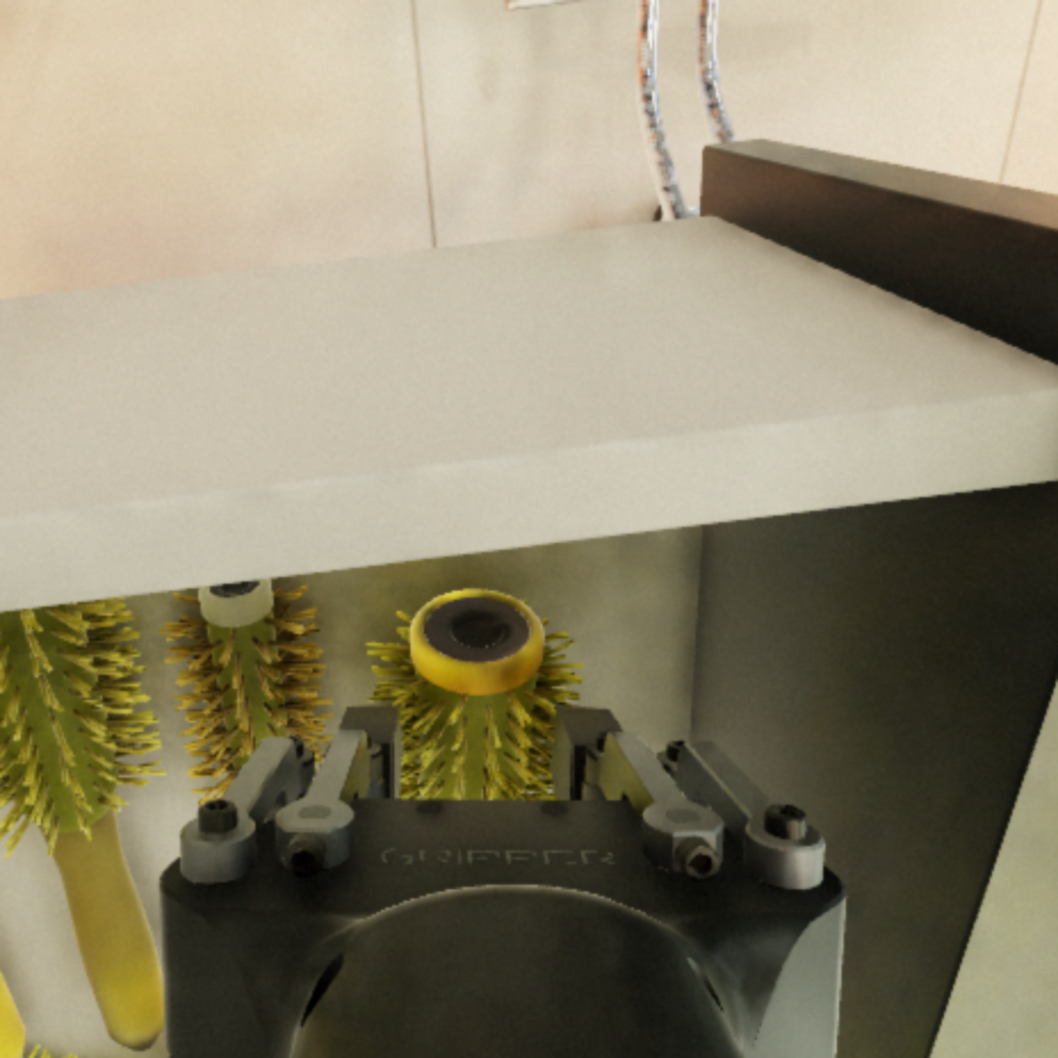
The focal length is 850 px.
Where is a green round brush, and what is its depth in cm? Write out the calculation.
Location: (457, 726)
Endpoints: (373, 695), (578, 695)
Size in the image = 578 - 373 = 205 px
Actual size ≈ 5.2 cm
Distance from the camera = focal length * actual size / size in the image = 850 * 5.2 / 205 = 21.6 cm
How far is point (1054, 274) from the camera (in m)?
0.100
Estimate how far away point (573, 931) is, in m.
0.081
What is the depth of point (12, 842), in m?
0.214
